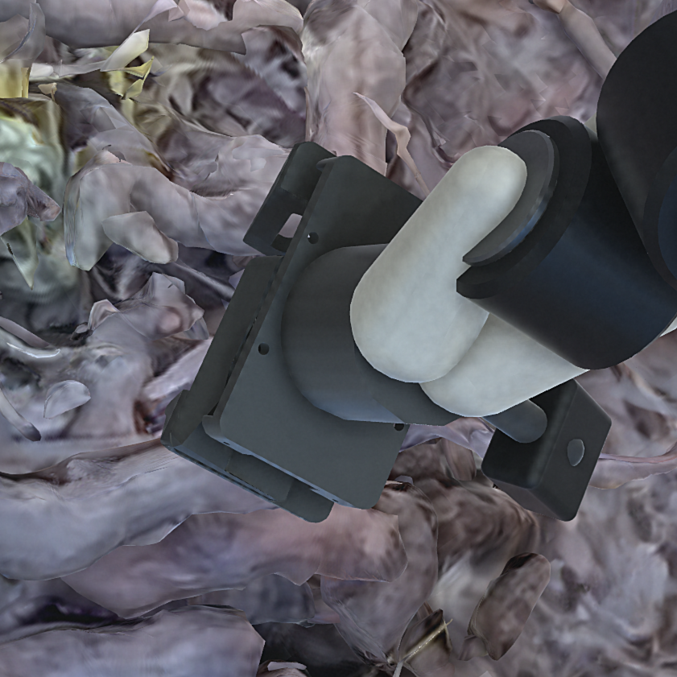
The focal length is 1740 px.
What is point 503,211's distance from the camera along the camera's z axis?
1.541ft

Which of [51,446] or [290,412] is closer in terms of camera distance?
[290,412]

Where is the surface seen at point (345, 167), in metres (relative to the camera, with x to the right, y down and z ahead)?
(0.002, -0.056, 0.568)

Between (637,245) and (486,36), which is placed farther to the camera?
(486,36)

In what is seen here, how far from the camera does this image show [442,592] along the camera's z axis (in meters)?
0.962

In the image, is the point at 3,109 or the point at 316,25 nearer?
the point at 3,109

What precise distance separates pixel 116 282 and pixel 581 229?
510 mm

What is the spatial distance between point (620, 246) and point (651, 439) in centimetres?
54.9

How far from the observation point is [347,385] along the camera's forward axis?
531mm

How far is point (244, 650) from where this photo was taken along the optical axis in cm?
81.9

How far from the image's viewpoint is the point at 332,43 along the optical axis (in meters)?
0.976

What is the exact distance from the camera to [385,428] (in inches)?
22.72

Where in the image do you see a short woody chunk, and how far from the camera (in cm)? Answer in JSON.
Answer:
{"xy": [503, 604], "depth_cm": 91.4}

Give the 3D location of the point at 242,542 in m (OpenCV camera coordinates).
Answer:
(-0.045, 0.096, 0.823)

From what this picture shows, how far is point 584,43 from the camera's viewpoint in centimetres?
103.0

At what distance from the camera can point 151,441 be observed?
811mm

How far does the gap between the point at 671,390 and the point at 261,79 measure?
297 mm

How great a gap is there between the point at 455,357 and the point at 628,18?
23.27 inches
